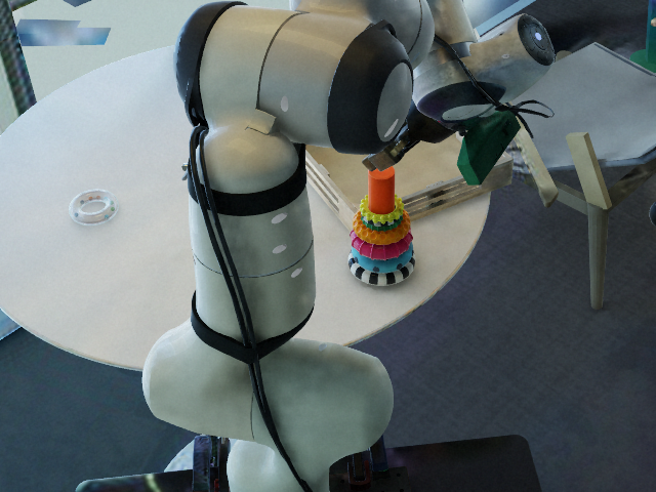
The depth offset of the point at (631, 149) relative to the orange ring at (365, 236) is 1.20 meters.
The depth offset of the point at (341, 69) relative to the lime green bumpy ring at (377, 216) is -0.72 meters.
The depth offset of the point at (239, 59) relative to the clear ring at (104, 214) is -0.88 meters.
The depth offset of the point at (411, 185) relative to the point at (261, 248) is 0.93 meters.
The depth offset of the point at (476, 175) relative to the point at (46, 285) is -0.29 meters.
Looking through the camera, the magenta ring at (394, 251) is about 1.62 meters away.
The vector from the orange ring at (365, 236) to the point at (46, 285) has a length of 0.51 meters.
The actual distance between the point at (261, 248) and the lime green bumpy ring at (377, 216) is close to 0.70 meters.
